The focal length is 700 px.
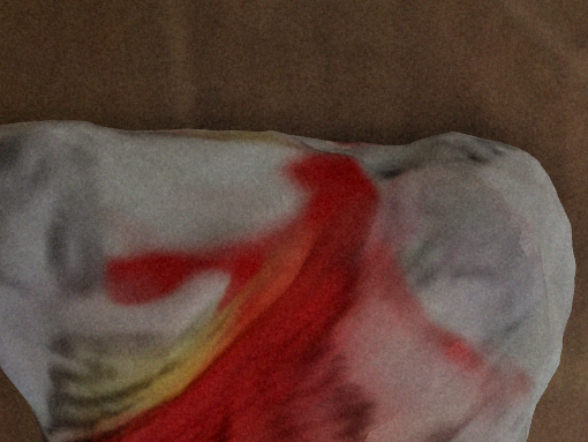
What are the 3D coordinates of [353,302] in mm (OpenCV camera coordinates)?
(7, 10, 87)

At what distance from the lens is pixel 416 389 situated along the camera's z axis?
85mm

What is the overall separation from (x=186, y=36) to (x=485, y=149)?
0.05 m

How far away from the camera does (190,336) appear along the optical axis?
0.08 metres

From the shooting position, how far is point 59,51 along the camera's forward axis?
4.32 inches

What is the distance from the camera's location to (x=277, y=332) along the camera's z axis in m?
0.09

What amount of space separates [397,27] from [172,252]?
0.05 meters

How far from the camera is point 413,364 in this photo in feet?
0.28

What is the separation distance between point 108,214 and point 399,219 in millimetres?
36

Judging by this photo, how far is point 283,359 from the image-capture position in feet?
0.28

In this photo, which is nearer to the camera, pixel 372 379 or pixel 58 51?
pixel 372 379

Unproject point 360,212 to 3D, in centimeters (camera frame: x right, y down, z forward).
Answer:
(0.8, -0.1, 8.9)

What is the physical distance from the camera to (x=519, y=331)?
0.289 feet

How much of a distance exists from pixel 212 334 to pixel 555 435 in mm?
87

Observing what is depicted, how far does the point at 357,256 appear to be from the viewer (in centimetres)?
8.8

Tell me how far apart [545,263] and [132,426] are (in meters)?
0.06

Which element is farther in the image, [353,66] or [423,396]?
[353,66]

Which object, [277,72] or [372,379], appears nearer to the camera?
[372,379]

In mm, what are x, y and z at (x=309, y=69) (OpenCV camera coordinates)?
(2, -24, 111)

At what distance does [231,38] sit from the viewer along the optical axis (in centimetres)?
10.9

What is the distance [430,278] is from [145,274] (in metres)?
0.04
